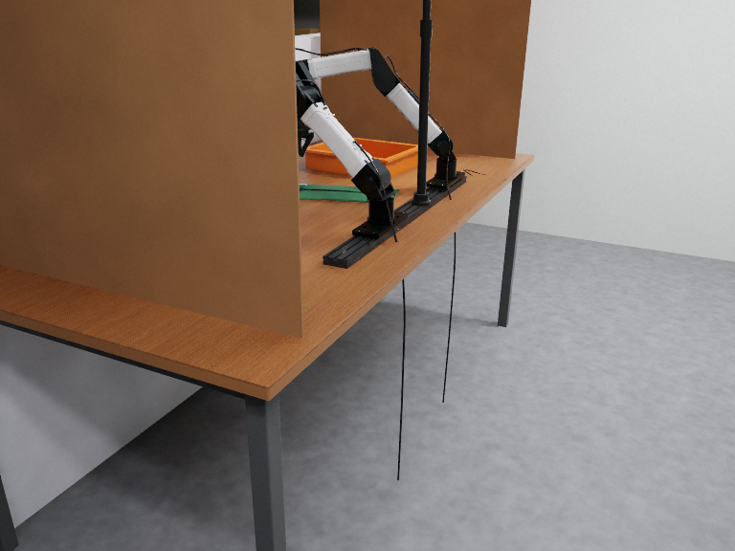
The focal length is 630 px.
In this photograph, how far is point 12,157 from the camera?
1.22 meters

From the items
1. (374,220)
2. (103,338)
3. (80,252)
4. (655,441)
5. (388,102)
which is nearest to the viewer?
(103,338)

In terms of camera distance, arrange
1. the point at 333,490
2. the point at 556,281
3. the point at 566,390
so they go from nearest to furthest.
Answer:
the point at 333,490 → the point at 566,390 → the point at 556,281

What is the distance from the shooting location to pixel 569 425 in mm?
2097

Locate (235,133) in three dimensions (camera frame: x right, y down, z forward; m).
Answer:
(-0.205, -0.222, 0.978)

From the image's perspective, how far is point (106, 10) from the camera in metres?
1.00

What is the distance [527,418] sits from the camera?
212.9 centimetres

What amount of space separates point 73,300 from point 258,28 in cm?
64.1

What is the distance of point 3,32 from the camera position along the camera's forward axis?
1.11 m

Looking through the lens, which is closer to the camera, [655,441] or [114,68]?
[114,68]

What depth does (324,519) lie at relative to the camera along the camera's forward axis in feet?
5.55

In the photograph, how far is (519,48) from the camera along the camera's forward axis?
227.7 cm

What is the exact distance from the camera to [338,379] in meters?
2.34

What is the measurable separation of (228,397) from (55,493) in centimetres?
63.1

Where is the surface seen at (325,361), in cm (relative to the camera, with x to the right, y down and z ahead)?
(-16.4, 33.7, 246.5)

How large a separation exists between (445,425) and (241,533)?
2.491ft

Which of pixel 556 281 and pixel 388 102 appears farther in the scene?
pixel 556 281

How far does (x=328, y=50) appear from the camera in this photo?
8.497 ft

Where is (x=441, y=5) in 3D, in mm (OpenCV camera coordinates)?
(277, -1008, 2339)

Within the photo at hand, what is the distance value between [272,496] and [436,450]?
3.309 feet

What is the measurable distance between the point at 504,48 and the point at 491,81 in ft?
0.41

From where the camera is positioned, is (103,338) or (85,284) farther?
(85,284)

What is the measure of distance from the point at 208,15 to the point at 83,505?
4.620 ft
